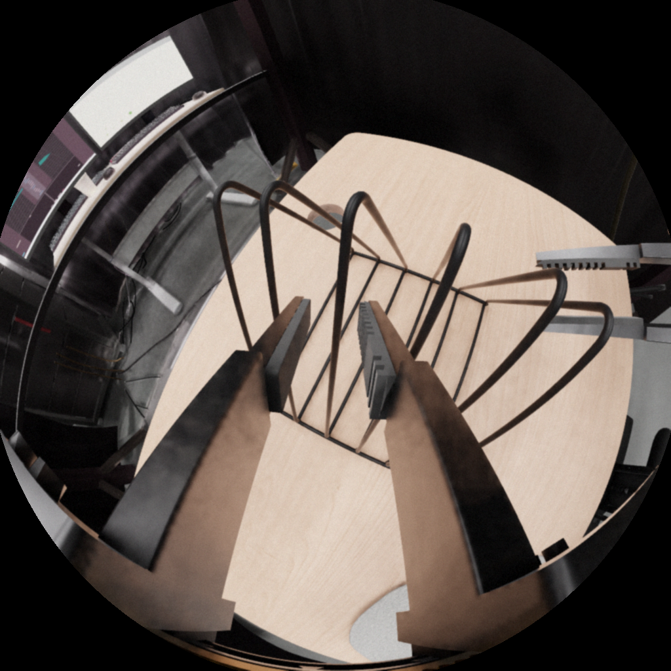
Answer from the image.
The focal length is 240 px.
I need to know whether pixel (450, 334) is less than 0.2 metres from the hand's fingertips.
Yes.
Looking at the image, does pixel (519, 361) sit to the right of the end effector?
Yes.
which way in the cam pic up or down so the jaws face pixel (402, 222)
Up.
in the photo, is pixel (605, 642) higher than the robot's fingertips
No.
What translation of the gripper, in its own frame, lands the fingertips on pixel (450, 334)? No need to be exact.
Right 0.11 metres, down 0.06 metres, forward 0.11 metres.
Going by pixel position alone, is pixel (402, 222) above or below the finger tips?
Above.
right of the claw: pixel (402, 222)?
Yes.
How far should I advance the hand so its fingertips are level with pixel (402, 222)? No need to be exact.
0.21 metres.
